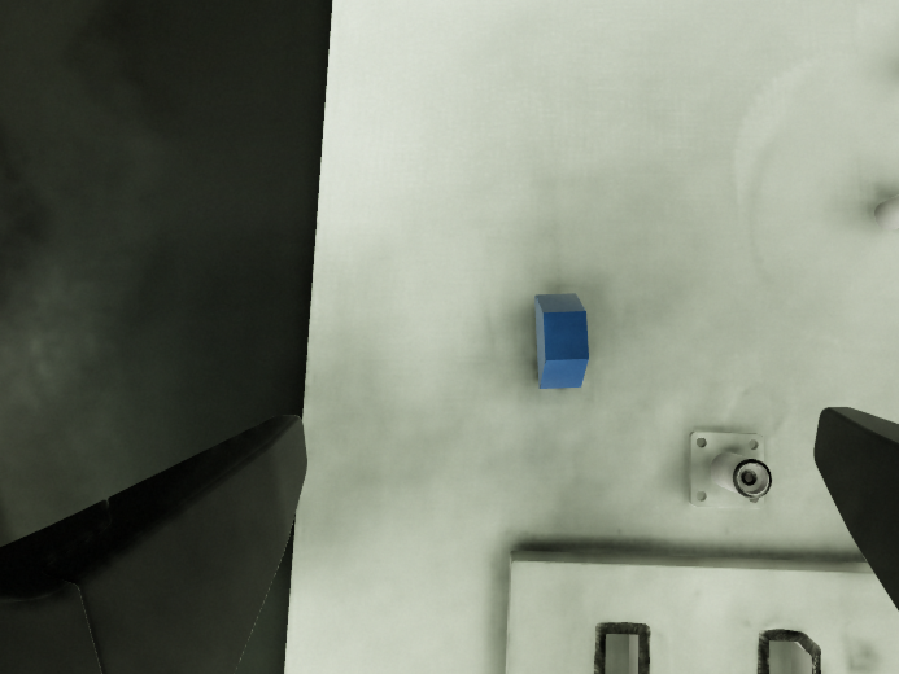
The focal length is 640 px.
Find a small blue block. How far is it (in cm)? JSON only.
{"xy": [553, 344], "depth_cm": 13.0}
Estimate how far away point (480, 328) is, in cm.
15.7
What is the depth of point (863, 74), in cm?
16.6
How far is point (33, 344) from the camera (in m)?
0.161
